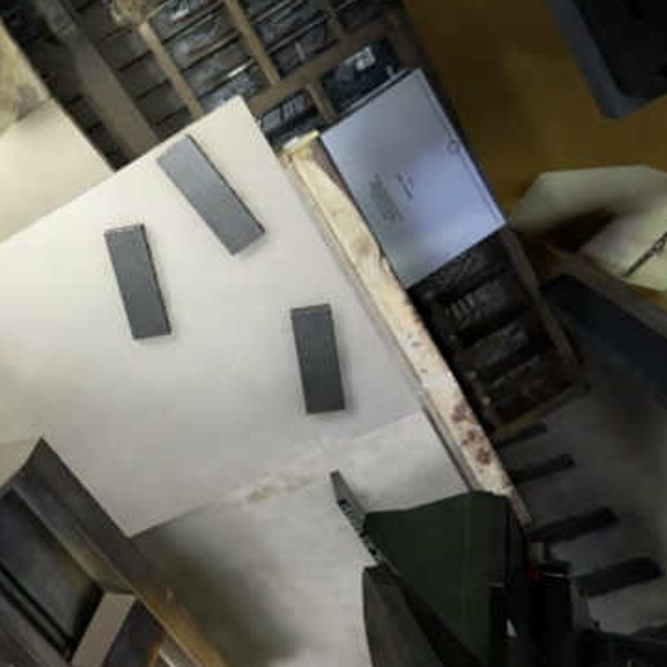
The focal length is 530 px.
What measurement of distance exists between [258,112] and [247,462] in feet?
1.249

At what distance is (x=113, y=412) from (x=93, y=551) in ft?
0.432

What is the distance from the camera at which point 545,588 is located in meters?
0.323

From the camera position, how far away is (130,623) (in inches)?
8.88

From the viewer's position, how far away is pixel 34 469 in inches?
7.61

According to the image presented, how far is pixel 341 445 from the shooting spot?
0.379m

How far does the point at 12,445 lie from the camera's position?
0.678ft

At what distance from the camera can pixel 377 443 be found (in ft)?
1.255

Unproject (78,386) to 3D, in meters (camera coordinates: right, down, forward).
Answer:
(-0.165, 0.033, 0.322)

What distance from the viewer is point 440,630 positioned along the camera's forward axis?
9.6 cm

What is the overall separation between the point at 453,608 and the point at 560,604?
0.053 meters

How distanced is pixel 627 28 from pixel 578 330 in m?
0.503

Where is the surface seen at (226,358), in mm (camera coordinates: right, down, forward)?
(-71, 12, 330)

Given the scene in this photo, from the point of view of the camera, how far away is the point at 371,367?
1.152 ft

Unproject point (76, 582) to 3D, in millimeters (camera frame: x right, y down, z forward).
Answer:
(-109, 99, 226)

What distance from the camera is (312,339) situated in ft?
1.071

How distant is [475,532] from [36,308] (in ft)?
0.854
